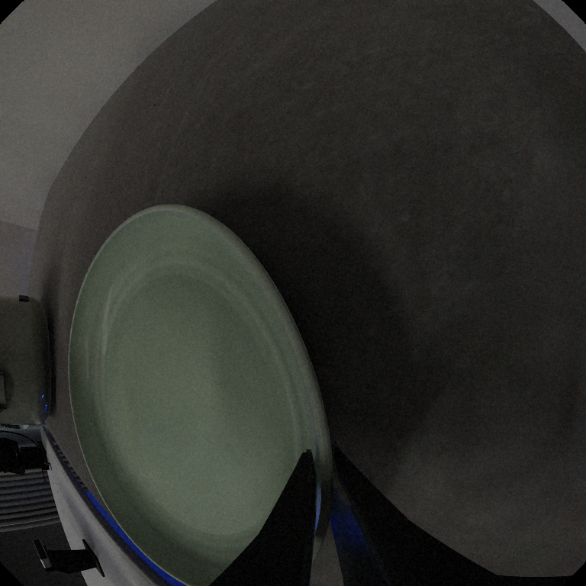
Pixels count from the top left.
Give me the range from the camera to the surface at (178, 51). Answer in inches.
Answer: I'd estimate 10.0in.
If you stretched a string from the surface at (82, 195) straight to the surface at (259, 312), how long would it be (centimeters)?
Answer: roughly 43.6cm
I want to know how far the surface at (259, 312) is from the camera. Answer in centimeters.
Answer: Looks like 9.6cm.
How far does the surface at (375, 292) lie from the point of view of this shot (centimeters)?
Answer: Roughly 9.4cm.
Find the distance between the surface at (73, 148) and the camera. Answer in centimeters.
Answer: Maybe 56.7cm.
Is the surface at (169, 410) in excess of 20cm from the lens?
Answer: No
